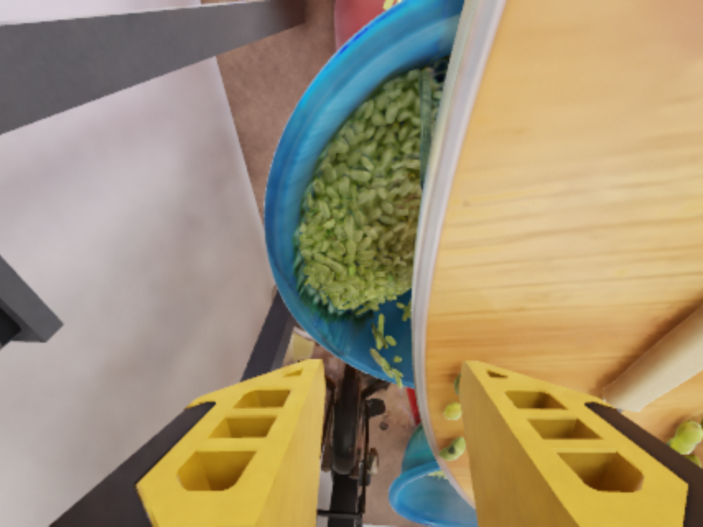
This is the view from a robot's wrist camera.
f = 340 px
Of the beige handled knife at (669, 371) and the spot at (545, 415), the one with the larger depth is the beige handled knife at (669, 371).
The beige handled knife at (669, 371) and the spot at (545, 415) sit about 13.1 centimetres from each other.
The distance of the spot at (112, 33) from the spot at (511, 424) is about 32.4 centimetres.
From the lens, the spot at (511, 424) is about 6.3 centimetres away.
